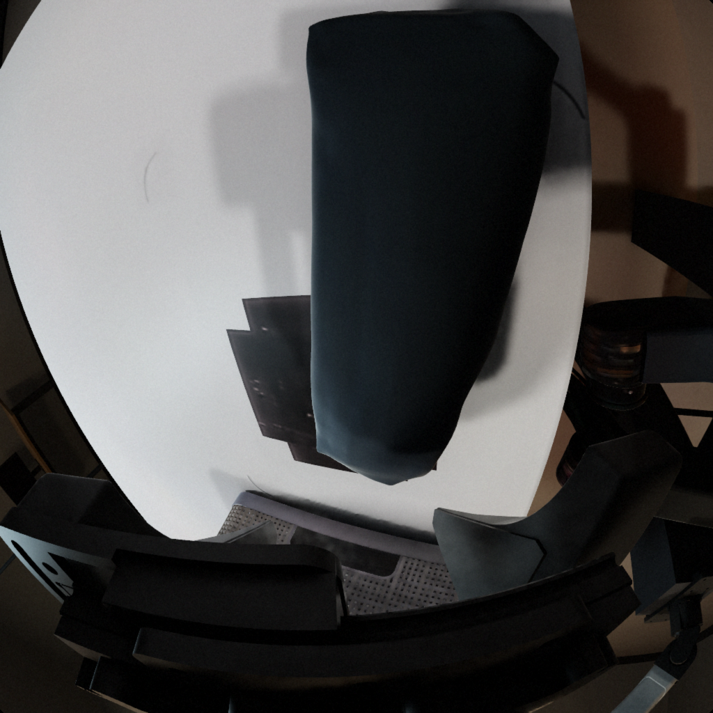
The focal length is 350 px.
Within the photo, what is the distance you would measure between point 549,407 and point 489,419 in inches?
1.44

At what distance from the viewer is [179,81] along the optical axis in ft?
0.480

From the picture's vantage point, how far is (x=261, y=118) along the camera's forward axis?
14.8cm

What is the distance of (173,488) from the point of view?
0.448 metres

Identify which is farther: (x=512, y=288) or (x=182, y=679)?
(x=512, y=288)

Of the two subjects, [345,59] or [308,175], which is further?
[308,175]

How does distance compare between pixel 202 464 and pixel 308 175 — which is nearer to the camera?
pixel 308 175

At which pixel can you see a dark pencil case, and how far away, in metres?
(412,292), 0.104 metres

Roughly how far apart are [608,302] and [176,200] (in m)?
0.515

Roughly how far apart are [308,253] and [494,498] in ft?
0.682

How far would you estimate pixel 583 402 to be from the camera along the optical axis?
1.667ft

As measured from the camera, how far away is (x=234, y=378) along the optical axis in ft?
0.836

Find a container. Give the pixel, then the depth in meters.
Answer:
[327,526], 0.299 meters

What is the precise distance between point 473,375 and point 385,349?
3.8cm

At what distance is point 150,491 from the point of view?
522mm

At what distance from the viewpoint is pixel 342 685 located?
0.023 metres

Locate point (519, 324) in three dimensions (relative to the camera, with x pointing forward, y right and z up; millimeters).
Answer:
(158, 81, 16)

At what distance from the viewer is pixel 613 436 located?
16.68 inches

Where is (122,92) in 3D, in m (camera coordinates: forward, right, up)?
(0.159, -0.172, 0.194)
